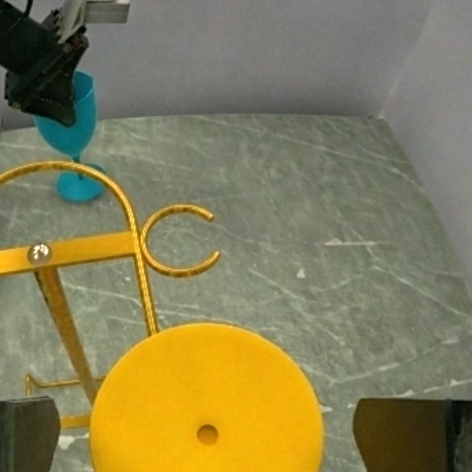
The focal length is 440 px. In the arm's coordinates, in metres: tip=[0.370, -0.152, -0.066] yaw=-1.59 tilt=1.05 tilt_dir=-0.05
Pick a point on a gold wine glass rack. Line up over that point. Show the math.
Gold wine glass rack: pixel (48, 278)
Spot straight below the gripper: (203, 415)
Gap right in the picture: about -0.061 m
Gap up in the picture: about 0.057 m
Picture right, in the arm's axes = (cos(yaw), sin(yaw)) = (cos(-1.59), sin(-1.59)) = (-0.019, -1.000)
Picture up, in the arm's axes = (-sin(yaw), cos(yaw)) = (1.000, -0.019)
Move = gap right * picture right + gap up * picture up = -0.061 * (-0.019, -1.000) + 0.057 * (1.000, -0.019) = (0.058, 0.060) m
Goal = tip + move = (0.370, -0.152) + (0.058, 0.060) = (0.428, -0.092) m
Length of the move = sqrt(0.058^2 + 0.060^2) = 0.083 m
Lined up before moving (within 0.02 m)? 0.083 >= 0.02, so no
